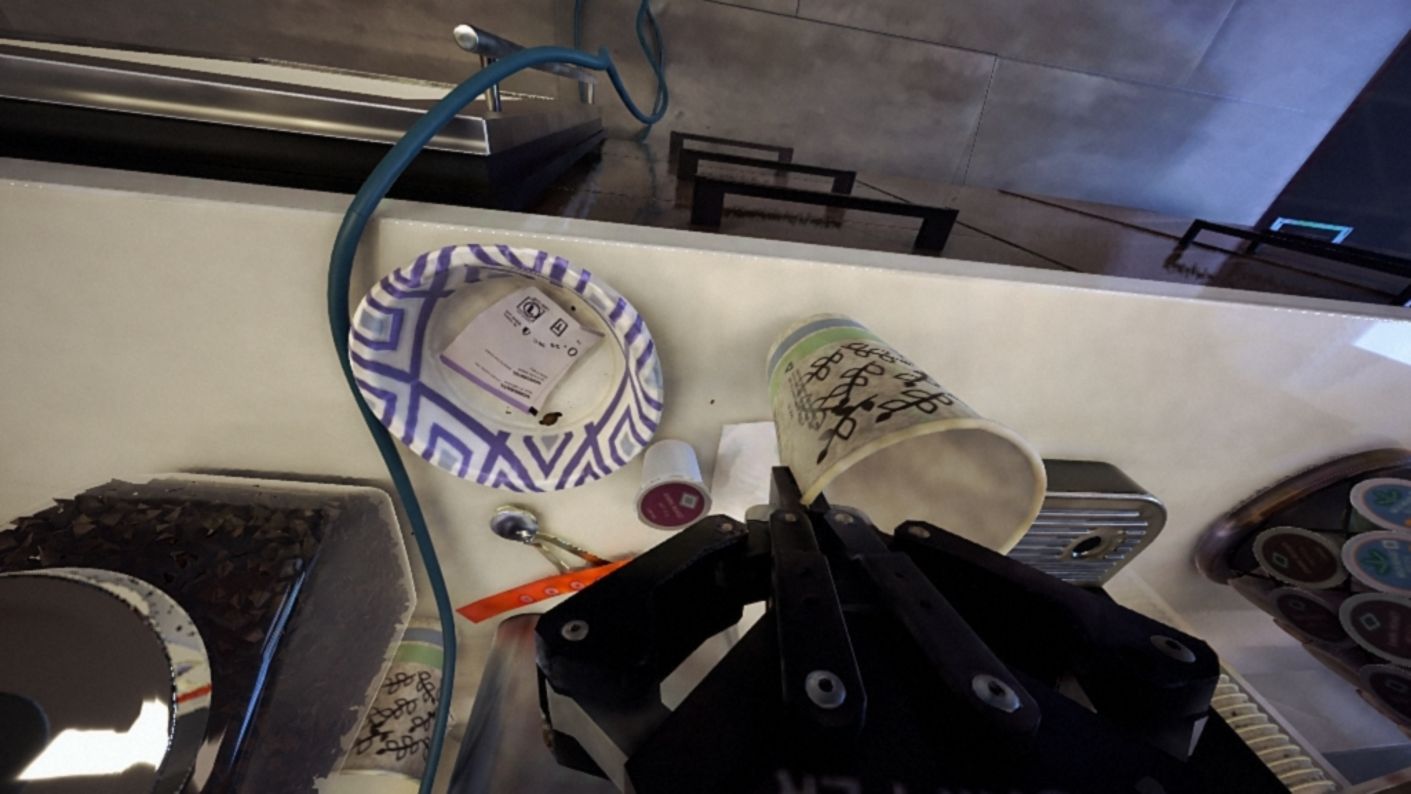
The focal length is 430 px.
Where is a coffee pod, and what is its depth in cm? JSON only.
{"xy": [664, 496], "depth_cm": 26.8}
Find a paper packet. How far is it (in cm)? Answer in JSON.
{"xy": [514, 370], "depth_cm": 25.0}
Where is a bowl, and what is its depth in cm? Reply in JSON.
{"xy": [604, 408], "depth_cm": 27.3}
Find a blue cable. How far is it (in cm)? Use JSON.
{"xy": [425, 131], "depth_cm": 21.0}
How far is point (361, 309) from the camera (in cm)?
19.2
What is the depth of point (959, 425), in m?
0.12
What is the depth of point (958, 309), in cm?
26.4
